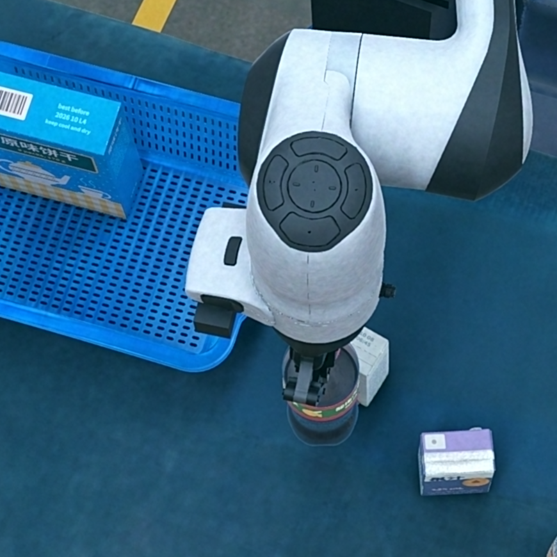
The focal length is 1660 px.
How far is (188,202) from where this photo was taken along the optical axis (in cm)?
169.1

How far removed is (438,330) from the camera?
1.634 metres

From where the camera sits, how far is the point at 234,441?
1607mm

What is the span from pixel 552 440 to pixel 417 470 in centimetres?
13.3

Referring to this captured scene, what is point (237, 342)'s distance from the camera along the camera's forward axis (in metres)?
1.640

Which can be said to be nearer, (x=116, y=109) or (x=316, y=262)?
(x=316, y=262)

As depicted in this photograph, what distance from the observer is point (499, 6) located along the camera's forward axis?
3.396ft

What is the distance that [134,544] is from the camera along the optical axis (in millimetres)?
1578

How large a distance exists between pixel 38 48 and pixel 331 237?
0.863m

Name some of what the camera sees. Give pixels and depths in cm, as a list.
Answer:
- blue cookie box (82,156): 155.0 cm
- blue basket (5,56): 163.7 cm

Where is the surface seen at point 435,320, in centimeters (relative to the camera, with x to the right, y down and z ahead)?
(15.5, 4.1, 163.8)

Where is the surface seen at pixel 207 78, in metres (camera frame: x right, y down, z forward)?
(-0.075, -0.209, 1.737)

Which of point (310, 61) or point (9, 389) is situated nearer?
point (310, 61)

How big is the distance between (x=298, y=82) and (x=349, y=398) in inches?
15.62

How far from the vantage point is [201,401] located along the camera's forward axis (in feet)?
5.320

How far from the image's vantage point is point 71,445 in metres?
1.613

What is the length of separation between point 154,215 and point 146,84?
14.1 cm
